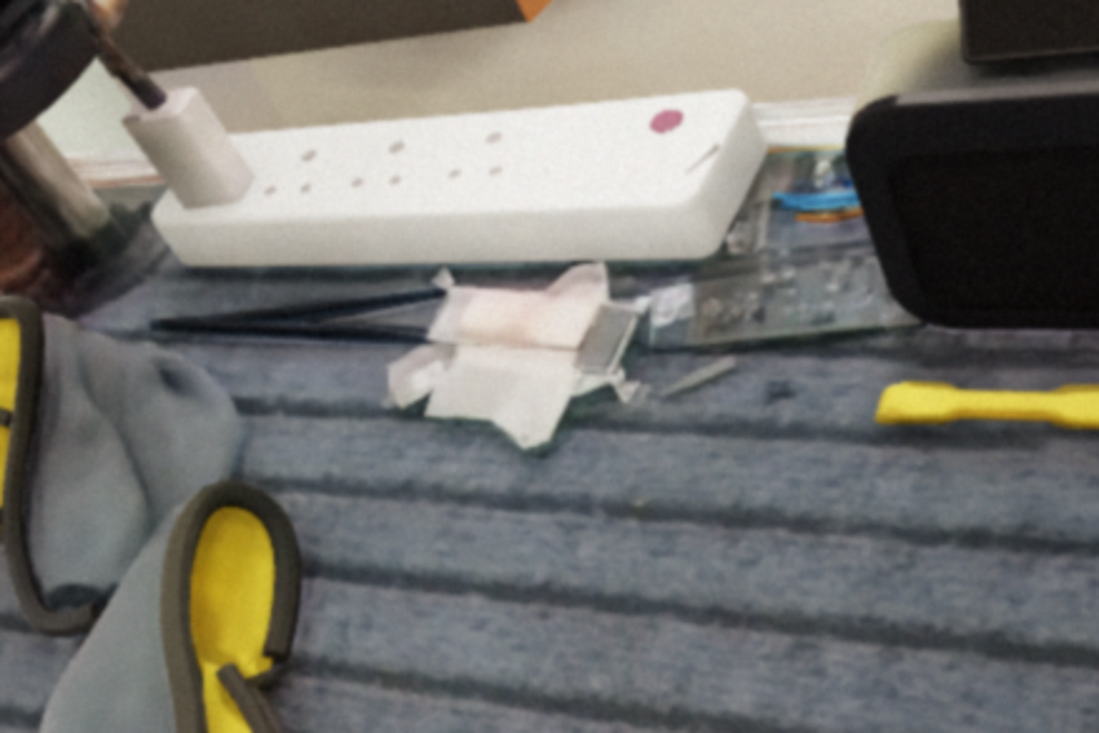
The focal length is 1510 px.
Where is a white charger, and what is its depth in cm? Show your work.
Pixel: (171, 134)
Edge pixels: (160, 108), (229, 202)
Span in the image = sqrt((229 - 160)^2 + (202 - 108)^2) = 117 px
True span: about 4.9 cm
Depth = focal length * true span / span in the image = 1510 * 4.9 / 117 = 63.2 cm
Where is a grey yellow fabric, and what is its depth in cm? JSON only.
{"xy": [109, 480], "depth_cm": 52.7}
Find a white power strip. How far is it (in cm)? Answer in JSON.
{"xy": [553, 209], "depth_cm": 54.9}
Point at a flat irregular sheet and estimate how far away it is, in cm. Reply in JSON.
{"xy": [495, 352], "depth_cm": 53.5}
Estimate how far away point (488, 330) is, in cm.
54.2
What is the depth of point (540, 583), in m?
0.473
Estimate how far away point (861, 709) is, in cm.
40.4
